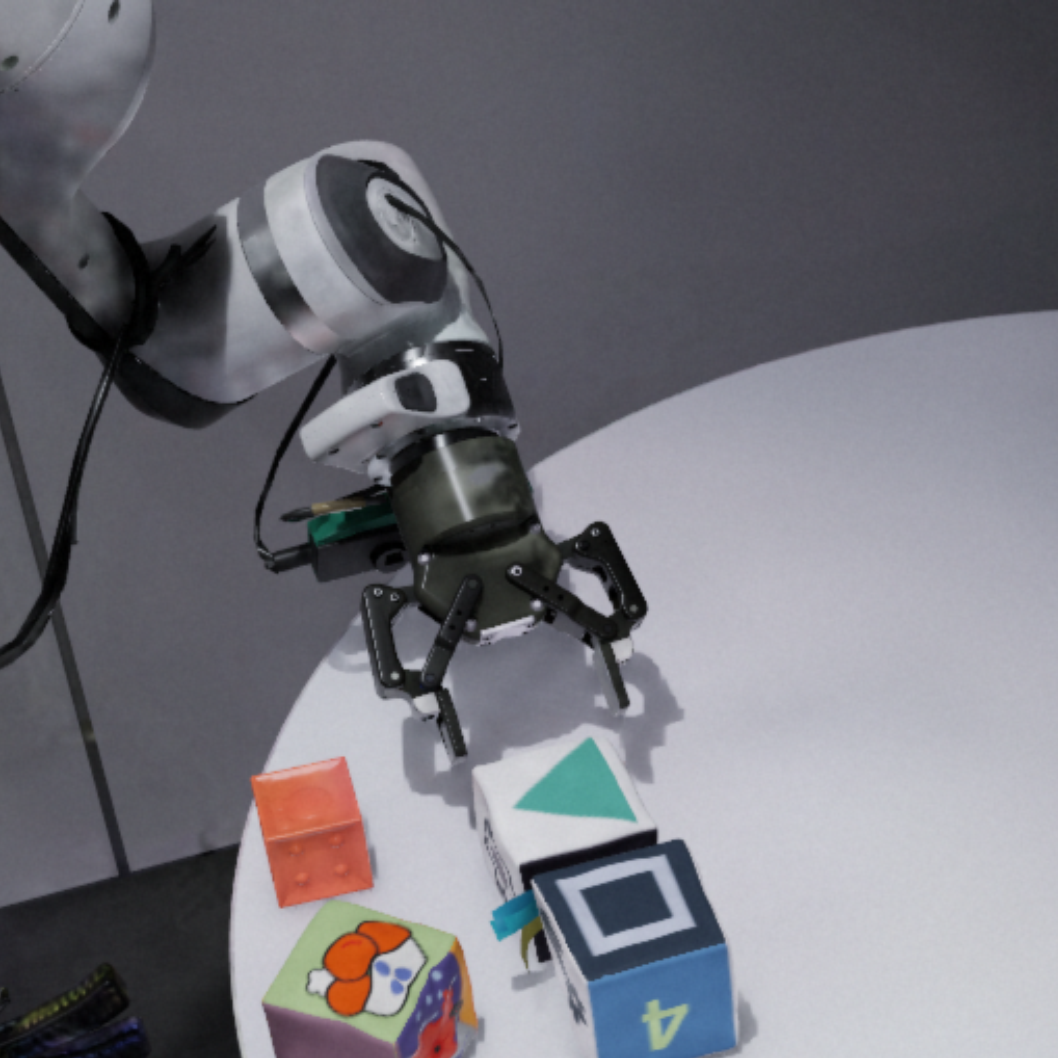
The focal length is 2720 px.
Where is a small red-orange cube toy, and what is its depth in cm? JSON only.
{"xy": [323, 838], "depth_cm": 145.8}
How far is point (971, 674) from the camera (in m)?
1.540
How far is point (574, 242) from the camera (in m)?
2.239
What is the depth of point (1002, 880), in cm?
142.2
